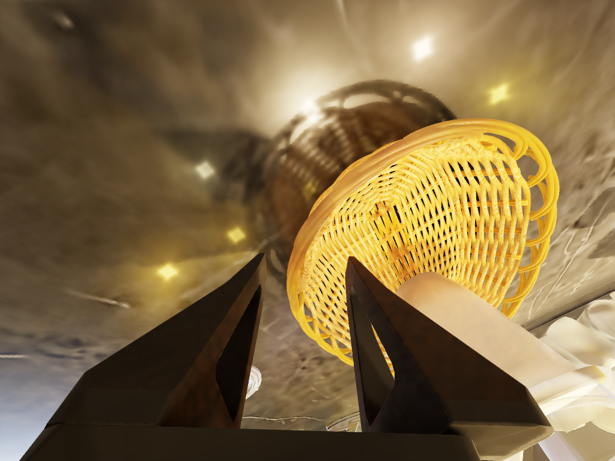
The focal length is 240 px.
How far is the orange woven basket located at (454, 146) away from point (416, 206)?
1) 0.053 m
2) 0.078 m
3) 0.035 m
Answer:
2
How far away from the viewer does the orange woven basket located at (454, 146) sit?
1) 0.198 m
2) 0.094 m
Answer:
2
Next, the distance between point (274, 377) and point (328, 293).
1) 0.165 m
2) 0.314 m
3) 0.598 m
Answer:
1
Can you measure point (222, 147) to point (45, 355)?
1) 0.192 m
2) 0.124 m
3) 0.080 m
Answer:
1
